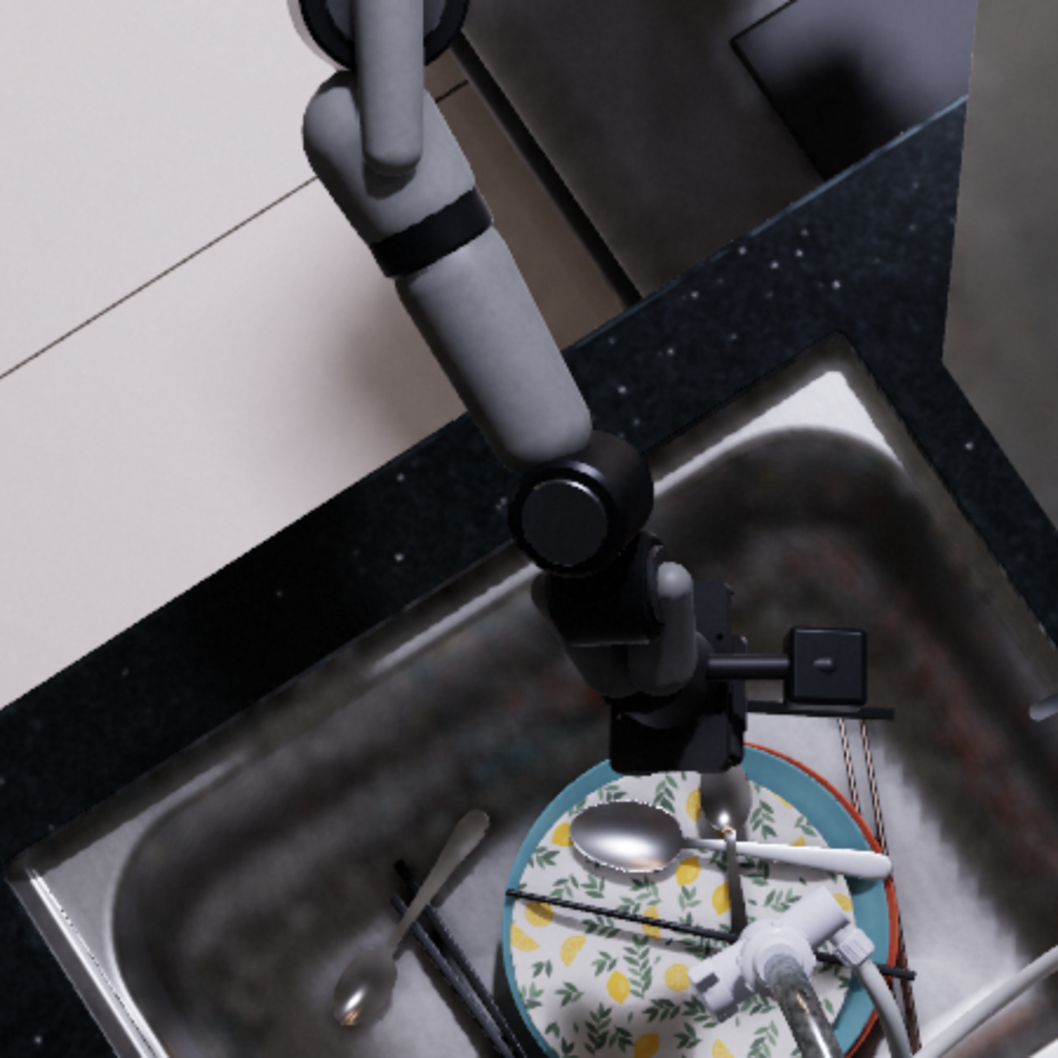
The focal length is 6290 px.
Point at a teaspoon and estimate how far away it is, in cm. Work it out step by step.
Location: (370, 974)
Edges: (340, 1022), (481, 810)
Span in the image = √((481 - 340)² + (1022 - 810)²) = 255 px
Physical span ≈ 14.8 cm
Depth = focal length × physical span / span in the image = 6290 × 14.8 / 255 = 365.1 cm
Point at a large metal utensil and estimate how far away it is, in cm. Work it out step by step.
Location: (605, 835)
Edges: (647, 802), (647, 872)
Span in the image = 872 - 802 = 70 px
Physical span ≈ 4.1 cm
Depth = focal length × physical span / span in the image = 6290 × 4.1 / 70 = 368.4 cm
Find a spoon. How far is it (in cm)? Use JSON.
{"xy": [720, 791], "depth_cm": 362.9}
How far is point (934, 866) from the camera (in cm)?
365.6
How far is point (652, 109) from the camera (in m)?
4.204
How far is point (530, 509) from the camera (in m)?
3.211
